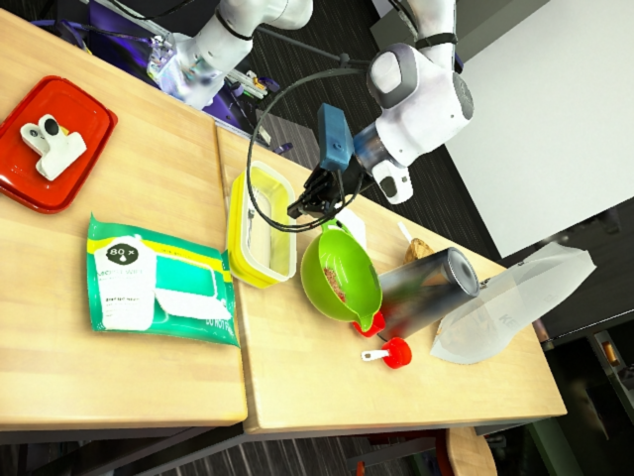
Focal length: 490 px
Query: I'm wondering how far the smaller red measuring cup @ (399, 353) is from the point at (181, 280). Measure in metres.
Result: 0.579 meters
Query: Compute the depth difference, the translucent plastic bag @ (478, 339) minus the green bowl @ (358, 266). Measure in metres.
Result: 0.196 meters
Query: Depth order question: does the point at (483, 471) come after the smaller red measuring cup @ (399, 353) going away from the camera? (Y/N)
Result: Y
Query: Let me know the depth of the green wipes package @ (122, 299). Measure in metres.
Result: 0.613 meters
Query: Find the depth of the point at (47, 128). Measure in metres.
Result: 0.620 meters
